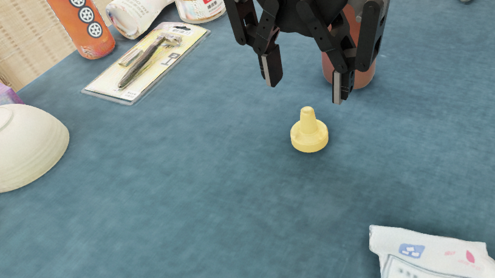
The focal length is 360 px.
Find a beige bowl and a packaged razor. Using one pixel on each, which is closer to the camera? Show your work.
Beige bowl: pixel (33, 149), depth ≈ 41.0 cm
Packaged razor: pixel (167, 51), depth ≈ 56.1 cm
Comparison: 41.0 < 56.1
Closer: beige bowl
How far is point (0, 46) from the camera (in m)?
0.999
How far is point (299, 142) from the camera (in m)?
0.388
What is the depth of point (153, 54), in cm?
55.9
